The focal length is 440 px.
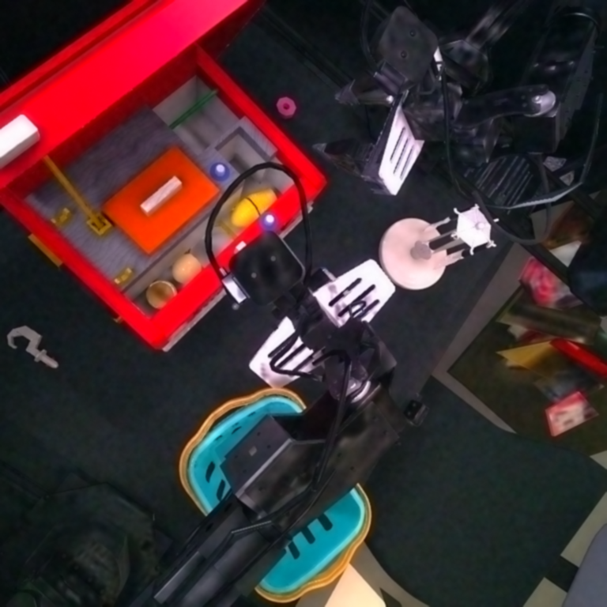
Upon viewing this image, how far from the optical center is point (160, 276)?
64.6cm

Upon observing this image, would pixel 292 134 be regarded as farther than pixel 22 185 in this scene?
Yes

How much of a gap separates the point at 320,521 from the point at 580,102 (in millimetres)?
689

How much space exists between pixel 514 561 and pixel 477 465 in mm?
242

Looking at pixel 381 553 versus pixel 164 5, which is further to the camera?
pixel 381 553

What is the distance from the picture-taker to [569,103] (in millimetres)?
369

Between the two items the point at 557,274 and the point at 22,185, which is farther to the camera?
the point at 557,274

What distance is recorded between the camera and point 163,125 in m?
0.57

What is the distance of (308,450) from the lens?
0.27 metres

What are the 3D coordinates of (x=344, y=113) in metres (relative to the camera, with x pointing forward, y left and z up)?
(0.846, -0.078, 0.363)

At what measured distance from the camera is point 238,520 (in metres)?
0.28

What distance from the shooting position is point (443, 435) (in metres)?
1.03

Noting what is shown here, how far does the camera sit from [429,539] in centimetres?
99.6

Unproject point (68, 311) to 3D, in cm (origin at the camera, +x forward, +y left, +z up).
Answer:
(69.2, 36.8, -1.3)

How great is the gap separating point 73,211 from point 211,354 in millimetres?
309

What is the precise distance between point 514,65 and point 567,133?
17.2cm

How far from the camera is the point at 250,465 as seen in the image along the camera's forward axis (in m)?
0.27
